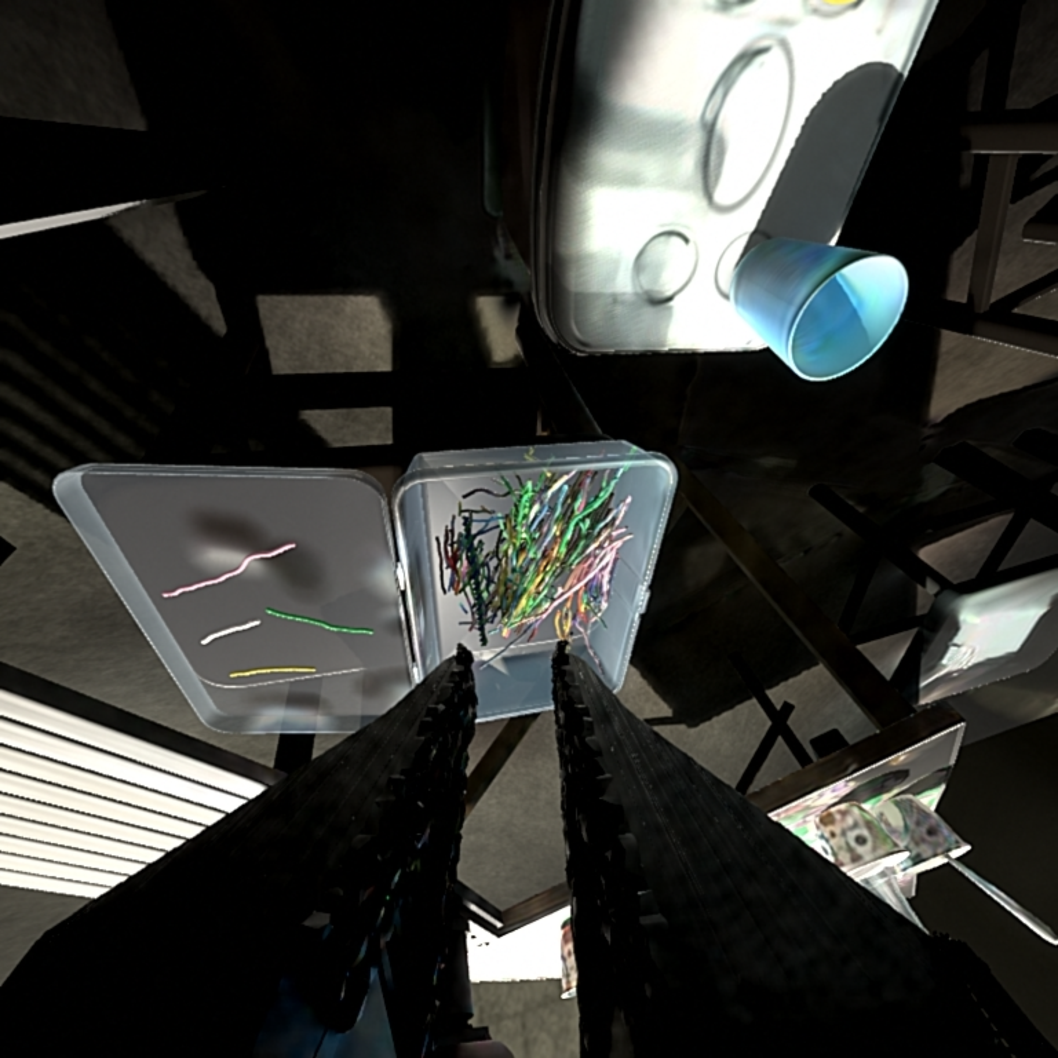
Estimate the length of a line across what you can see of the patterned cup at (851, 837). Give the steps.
Actual size ≈ 7.7 cm
Edge pixels: (825, 811), (882, 869)
Apparent size = √((882 − 825)² + (869 − 811)²) = 81 px
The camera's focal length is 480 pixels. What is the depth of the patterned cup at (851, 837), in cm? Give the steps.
Depth = focal length × actual size / apparent size = 480 × 7.7 / 81 = 45.6 cm
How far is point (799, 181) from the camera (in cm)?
31.4
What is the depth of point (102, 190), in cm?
29.8
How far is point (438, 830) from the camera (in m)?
0.083
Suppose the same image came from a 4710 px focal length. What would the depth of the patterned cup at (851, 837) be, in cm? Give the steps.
Depth = focal length × actual size / apparent size = 4710 × 7.7 / 81 = 447.7 cm
